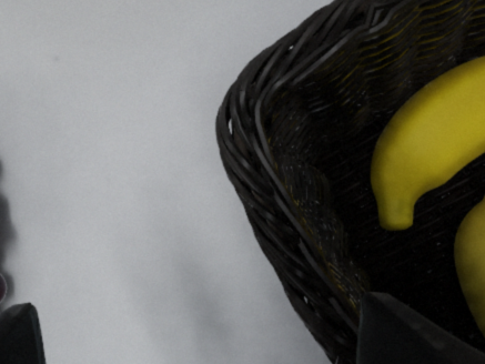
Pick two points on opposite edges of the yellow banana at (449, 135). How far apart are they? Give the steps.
Actual size ≈ 3.3 cm
Opposite edges: (418, 90), (468, 163)
Apparent size = √((468 - 418)² + (163 - 90)²) = 88 px
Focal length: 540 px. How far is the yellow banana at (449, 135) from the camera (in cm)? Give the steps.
Depth = focal length · actual size / apparent size = 540 · 3.3 / 88 = 20.2 cm
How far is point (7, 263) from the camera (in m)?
0.271
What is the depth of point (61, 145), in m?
0.264
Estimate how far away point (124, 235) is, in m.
0.262
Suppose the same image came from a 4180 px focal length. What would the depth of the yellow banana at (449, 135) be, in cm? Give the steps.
Depth = focal length · actual size / apparent size = 4180 · 3.3 / 88 = 156.8 cm
